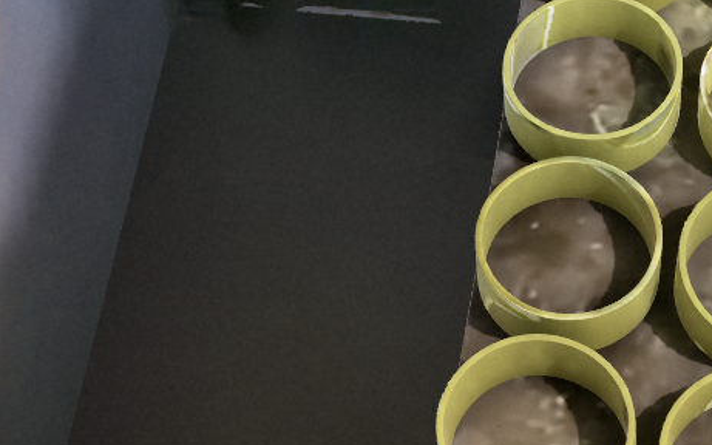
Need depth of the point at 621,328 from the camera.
approx. 21.4 inches
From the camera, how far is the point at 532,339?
approx. 20.8 inches
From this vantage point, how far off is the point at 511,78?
approx. 23.1 inches
